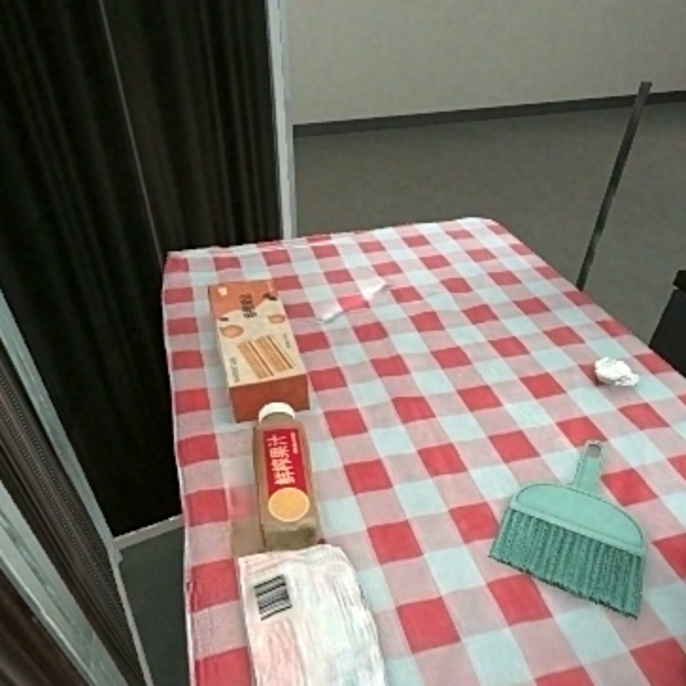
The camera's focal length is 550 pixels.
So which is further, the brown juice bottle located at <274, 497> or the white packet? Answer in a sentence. Looking at the brown juice bottle located at <274, 497> and the white packet, the one further back is the brown juice bottle.
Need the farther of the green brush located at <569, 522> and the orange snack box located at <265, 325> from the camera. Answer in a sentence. Seen from the camera, of the green brush located at <569, 522> and the orange snack box located at <265, 325> the further one is the orange snack box.
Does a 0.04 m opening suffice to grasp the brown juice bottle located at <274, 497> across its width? no
